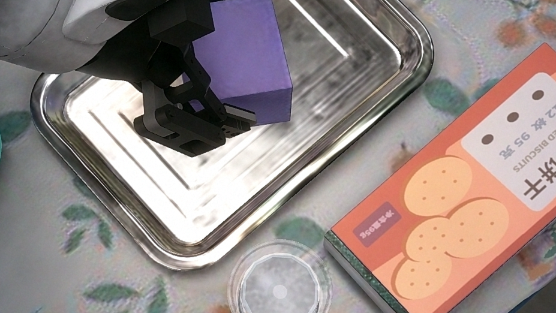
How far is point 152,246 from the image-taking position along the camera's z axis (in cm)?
82.7

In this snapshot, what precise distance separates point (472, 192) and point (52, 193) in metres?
0.290

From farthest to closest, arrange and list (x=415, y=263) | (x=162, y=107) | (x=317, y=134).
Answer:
(x=317, y=134) > (x=415, y=263) > (x=162, y=107)

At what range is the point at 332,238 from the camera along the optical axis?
2.648 feet

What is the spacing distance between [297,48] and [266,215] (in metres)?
0.132

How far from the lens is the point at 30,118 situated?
0.873 metres

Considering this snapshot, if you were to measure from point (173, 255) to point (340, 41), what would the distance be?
20.1 centimetres

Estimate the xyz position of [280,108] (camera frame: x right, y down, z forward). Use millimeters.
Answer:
(2, -33, 842)

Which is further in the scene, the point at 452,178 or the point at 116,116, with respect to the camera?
the point at 116,116

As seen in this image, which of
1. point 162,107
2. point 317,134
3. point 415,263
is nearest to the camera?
point 162,107

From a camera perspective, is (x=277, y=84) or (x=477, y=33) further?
(x=477, y=33)

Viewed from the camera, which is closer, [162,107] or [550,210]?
[162,107]

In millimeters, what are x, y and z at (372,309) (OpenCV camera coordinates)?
(64, 104, 835)

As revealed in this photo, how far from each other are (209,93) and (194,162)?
0.351 ft

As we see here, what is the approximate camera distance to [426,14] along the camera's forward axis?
900 mm

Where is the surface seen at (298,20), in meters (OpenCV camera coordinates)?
(0.015, -0.099, 0.895)

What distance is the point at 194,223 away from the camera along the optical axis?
849mm

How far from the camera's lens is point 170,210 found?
85.2 cm

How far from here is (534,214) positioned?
80.6 cm

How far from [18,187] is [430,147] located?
286 millimetres

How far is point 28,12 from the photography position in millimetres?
625

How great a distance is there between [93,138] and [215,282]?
13.5 cm

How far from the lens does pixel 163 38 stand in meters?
0.661
